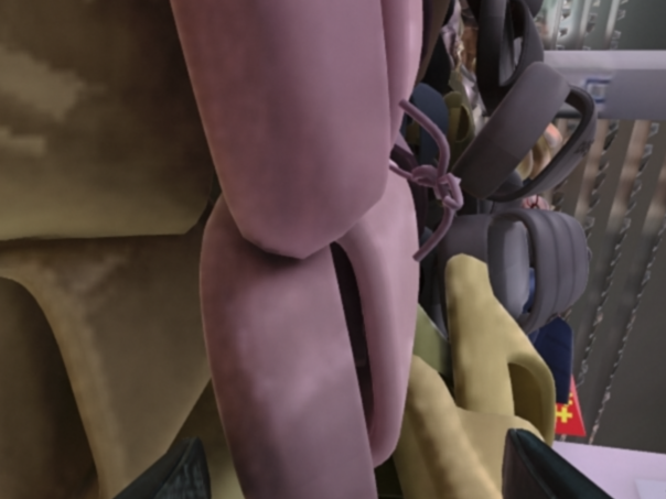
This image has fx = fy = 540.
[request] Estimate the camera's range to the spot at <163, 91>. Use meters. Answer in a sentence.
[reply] From the viewpoint of this photo, the spot at <163, 91> is 0.148 meters away.
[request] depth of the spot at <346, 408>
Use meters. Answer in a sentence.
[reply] Looking through the camera, the spot at <346, 408> is about 0.098 meters away.
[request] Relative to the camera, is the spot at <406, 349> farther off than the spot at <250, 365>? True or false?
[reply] true
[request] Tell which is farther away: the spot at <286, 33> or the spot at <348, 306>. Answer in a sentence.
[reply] Between the spot at <286, 33> and the spot at <348, 306>, the more distant from the lens is the spot at <348, 306>.
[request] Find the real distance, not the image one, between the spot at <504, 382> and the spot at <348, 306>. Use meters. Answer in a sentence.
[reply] The actual distance between the spot at <504, 382> and the spot at <348, 306> is close to 0.144 meters.
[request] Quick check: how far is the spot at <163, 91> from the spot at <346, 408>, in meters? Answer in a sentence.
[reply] Between the spot at <163, 91> and the spot at <346, 408>, the distance is 0.100 meters.
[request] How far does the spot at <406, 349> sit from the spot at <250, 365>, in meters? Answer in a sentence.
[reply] The estimated distance from the spot at <406, 349> to the spot at <250, 365> is 0.078 meters.
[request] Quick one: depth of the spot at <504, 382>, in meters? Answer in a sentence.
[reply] The depth at the spot at <504, 382> is 0.274 meters.
